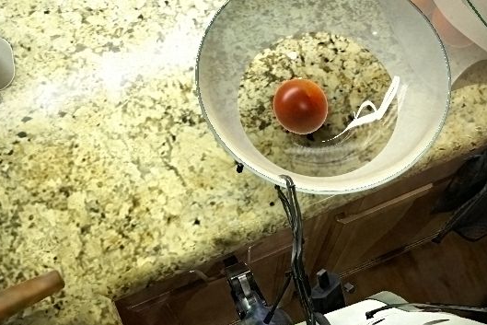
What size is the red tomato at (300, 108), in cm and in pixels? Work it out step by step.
Real span ~ 6.7 cm
Edges: (300, 78), (300, 134)
Span in pixels = 134 - 78 = 56 px
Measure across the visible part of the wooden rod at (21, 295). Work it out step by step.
Real span ~ 2.8 cm
Edges: (16, 284), (28, 307)
Span in pixels = sqrt((28 - 16)**2 + (307 - 284)**2) = 26 px
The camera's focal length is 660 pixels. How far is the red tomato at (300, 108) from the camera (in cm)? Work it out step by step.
Depth = focal length * real span / span in pixels = 660 * 6.7 / 56 = 79.0 cm
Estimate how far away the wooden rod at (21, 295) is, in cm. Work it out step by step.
Depth = focal length * real span / span in pixels = 660 * 2.8 / 26 = 71.1 cm
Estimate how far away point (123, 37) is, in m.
0.868
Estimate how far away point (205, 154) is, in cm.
82.4
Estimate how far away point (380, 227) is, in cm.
125.9
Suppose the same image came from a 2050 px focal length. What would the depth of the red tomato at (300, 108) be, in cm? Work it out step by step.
Depth = focal length * real span / span in pixels = 2050 * 6.7 / 56 = 245.3 cm
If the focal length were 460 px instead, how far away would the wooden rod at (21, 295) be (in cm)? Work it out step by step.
Depth = focal length * real span / span in pixels = 460 * 2.8 / 26 = 49.5 cm
